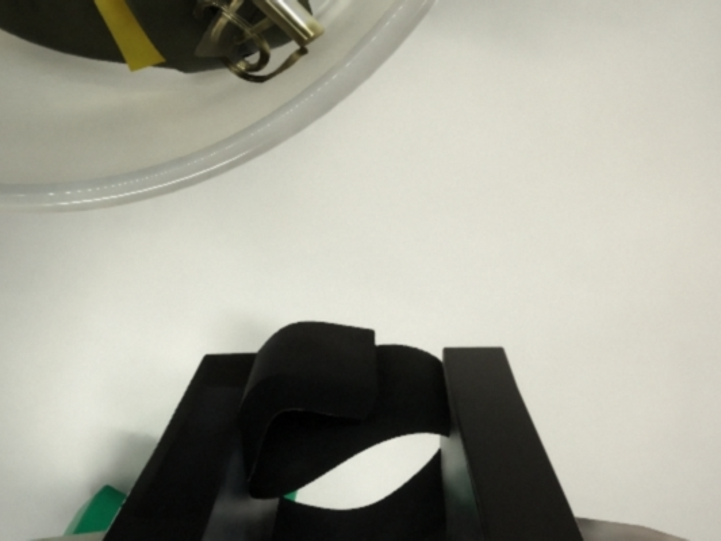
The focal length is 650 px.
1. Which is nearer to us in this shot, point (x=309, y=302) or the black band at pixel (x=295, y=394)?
The black band at pixel (x=295, y=394).
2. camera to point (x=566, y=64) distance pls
14.2 centimeters.
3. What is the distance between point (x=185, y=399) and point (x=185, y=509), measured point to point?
1.7 centimeters.
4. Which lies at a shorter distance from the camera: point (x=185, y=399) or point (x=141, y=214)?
Point (x=185, y=399).
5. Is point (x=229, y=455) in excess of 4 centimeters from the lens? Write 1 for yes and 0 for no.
1
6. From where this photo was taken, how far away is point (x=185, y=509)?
5.0 centimeters.
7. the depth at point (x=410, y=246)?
15.8 centimeters.
